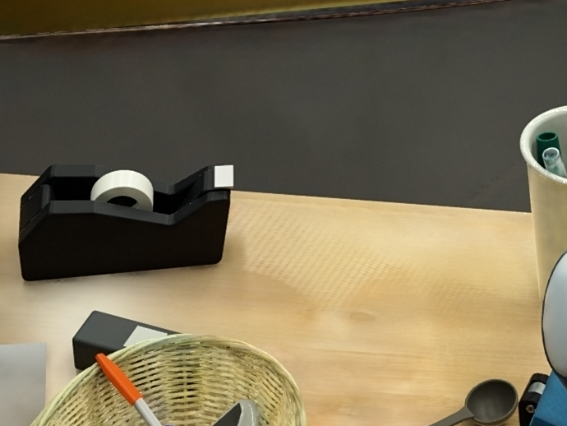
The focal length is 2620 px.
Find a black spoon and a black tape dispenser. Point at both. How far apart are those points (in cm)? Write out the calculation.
Black spoon: pixel (500, 397), depth ≈ 172.1 cm
Black tape dispenser: pixel (169, 219), depth ≈ 180.9 cm
Difference across the image ≈ 25.5 cm
Depth difference = 180.9 − 172.1 = 8.8 cm
Total distance = √(difference across the image² + depth difference²) = √(25.5² + 8.8²) = 27.0 cm
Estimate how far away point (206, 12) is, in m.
2.590
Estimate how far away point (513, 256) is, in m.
1.849
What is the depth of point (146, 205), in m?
1.810
